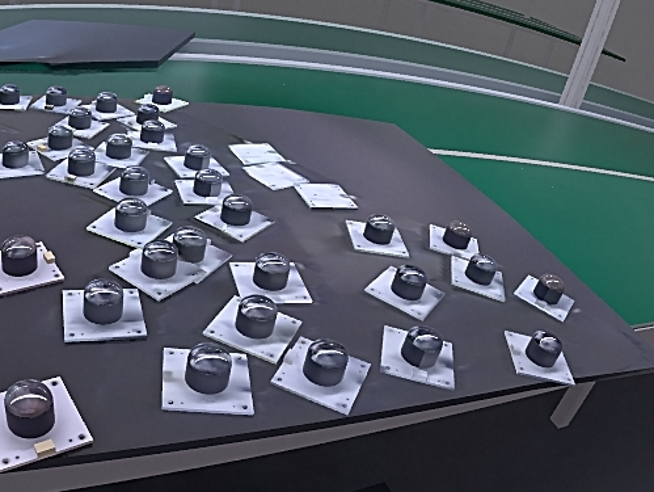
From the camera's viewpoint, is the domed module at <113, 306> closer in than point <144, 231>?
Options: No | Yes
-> Yes
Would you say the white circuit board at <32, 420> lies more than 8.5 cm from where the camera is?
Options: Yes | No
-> Yes
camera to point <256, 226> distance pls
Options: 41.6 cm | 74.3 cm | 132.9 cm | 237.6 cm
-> 41.6 cm
